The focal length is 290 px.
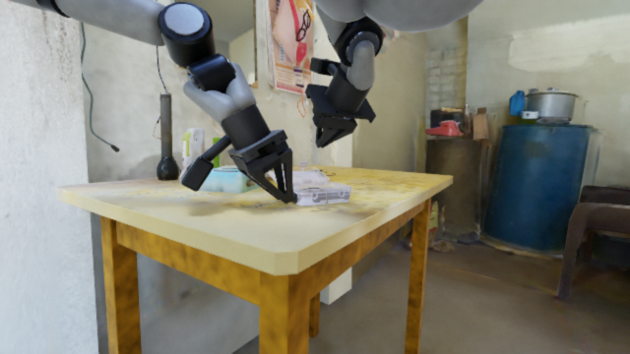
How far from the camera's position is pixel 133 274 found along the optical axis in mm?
594

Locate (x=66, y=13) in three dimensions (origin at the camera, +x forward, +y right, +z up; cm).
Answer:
(35.4, -30.8, 20.3)

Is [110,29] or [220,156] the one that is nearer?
[110,29]

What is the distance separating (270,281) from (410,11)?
30.2cm

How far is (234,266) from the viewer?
378mm

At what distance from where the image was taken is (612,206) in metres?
1.49

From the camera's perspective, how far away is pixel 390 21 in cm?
12.0

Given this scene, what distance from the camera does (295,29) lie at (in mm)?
1277

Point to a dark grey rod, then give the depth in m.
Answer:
[165, 173], 0.671 m

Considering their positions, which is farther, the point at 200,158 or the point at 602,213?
the point at 602,213

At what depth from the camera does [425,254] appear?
0.98 metres

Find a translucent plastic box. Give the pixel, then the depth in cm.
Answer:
(314, 193), 44.1 cm

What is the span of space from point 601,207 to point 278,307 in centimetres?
196.5

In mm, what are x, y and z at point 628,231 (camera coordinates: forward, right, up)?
(1470, 1615, -281)

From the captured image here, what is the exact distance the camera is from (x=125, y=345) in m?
0.59

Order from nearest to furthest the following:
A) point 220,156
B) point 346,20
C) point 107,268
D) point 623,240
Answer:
point 346,20 → point 107,268 → point 220,156 → point 623,240

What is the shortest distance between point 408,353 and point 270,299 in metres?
0.94

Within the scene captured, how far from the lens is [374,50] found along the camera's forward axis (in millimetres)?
347

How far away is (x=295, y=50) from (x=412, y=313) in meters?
1.18
